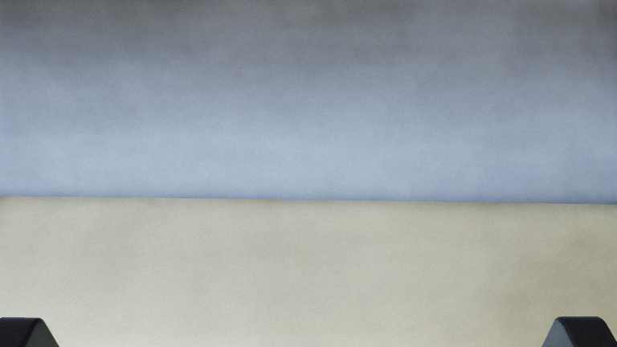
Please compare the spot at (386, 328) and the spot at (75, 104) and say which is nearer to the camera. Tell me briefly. The spot at (386, 328) is nearer.
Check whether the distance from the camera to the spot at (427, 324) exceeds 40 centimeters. No.
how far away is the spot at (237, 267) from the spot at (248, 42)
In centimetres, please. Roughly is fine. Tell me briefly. Approximately 13 centimeters.
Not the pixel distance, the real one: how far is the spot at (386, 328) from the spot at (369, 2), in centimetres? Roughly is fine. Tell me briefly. About 18 centimeters, straight-line.
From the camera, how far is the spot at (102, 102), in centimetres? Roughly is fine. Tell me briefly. Maybe 30 centimeters.
